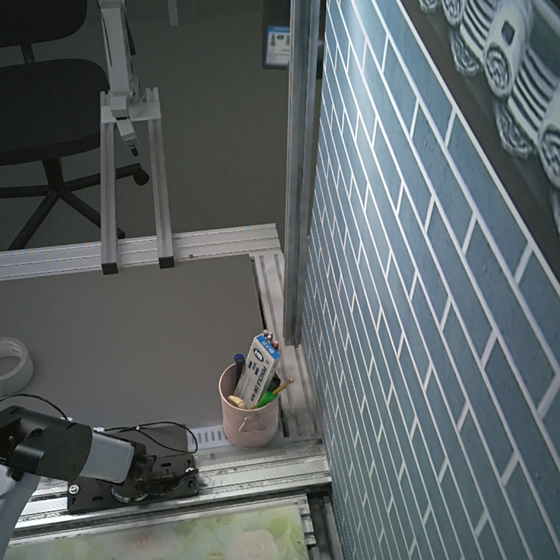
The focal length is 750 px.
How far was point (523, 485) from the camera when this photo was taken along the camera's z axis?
44.5 cm

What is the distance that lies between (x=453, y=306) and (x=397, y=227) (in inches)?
5.36

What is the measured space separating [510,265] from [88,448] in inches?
22.97

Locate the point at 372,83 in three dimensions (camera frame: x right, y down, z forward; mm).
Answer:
(84, -178, 677)

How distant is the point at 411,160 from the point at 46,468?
1.554 feet

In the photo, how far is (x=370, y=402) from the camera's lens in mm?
832

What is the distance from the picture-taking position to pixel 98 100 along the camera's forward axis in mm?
2348

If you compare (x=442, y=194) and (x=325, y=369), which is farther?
(x=325, y=369)

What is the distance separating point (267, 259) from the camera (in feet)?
4.982

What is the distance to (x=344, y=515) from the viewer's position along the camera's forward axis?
3.604 ft

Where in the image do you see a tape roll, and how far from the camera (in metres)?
[20,374], 1.276 metres

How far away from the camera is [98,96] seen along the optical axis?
2.363m

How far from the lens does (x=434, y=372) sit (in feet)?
1.929

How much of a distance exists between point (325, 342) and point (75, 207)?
1693mm

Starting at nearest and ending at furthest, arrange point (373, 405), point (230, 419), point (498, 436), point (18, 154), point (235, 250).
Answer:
point (498, 436)
point (373, 405)
point (230, 419)
point (235, 250)
point (18, 154)

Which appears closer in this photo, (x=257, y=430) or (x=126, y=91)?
(x=257, y=430)

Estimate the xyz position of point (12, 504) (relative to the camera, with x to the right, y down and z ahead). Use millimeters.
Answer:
(-266, 224, 742)

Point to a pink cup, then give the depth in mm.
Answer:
(261,426), 1182 mm

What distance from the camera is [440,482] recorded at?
0.606m
